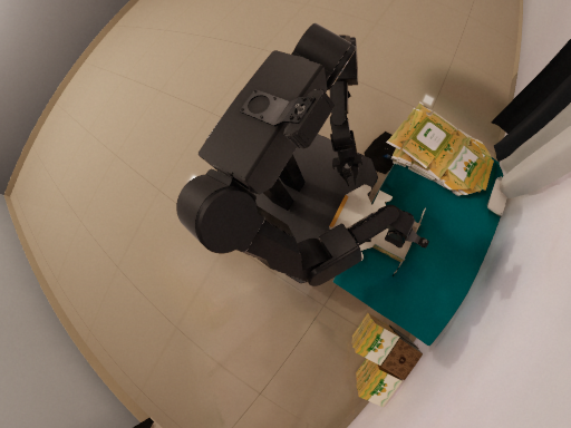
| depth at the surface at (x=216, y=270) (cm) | 141.9 |
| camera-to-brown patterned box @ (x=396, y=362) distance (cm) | 89.6 |
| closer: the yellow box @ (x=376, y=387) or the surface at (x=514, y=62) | yellow box @ (x=376, y=387) |
